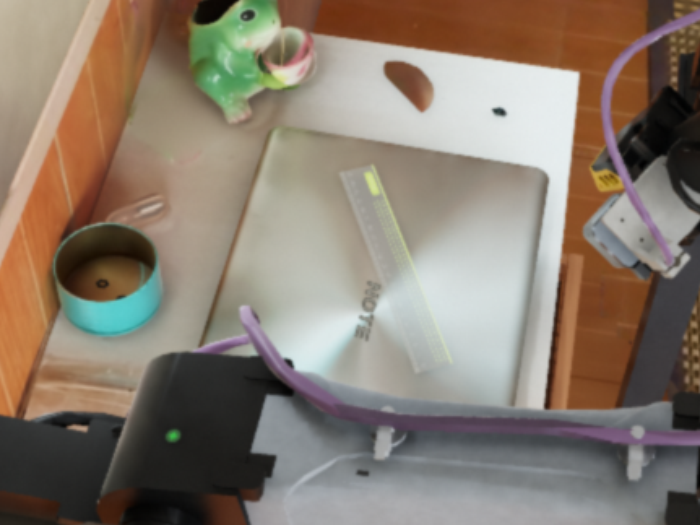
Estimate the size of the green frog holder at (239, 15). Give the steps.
True size: about 10.2 cm
Opposite edges: (201, 0), (278, 89)
Apparent size = sqrt((278 - 201)^2 + (89 - 0)^2) = 118 px
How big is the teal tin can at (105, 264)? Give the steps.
True size: about 9.0 cm
Opposite edges: (95, 224), (123, 334)
Apparent size = sqrt((123 - 95)^2 + (334 - 224)^2) = 114 px
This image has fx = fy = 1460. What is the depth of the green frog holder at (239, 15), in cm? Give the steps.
Distance = focal length * true size / apparent size = 1460 * 10.2 / 118 = 126.2 cm
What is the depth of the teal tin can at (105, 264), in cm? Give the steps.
Distance = focal length * true size / apparent size = 1460 * 9.0 / 114 = 115.3 cm
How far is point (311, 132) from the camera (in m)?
1.255
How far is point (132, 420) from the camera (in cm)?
60.4
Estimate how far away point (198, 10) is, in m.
1.272
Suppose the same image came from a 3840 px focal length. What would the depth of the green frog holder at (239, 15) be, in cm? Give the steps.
Distance = focal length * true size / apparent size = 3840 * 10.2 / 118 = 331.9 cm
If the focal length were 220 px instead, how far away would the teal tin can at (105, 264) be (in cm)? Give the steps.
Distance = focal length * true size / apparent size = 220 * 9.0 / 114 = 17.4 cm
